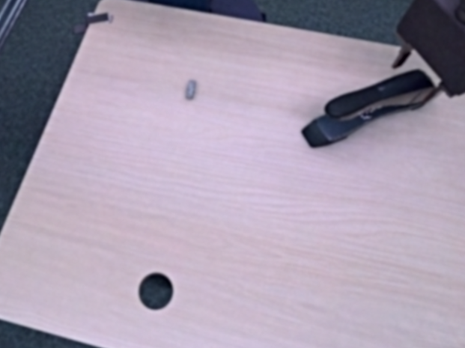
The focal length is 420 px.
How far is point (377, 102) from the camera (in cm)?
64.2
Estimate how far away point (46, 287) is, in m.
0.610
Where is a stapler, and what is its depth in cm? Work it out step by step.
Position in the image: (320, 129)
Edges: (301, 134), (433, 79)
Size in the image = sqrt((433 - 301)**2 + (134 - 79)**2) = 143 px
Physical size ~ 22.5 cm
Distance from the camera = focal length * physical size / size in the image = 420 * 22.5 / 143 = 66.1 cm
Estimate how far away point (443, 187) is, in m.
0.666
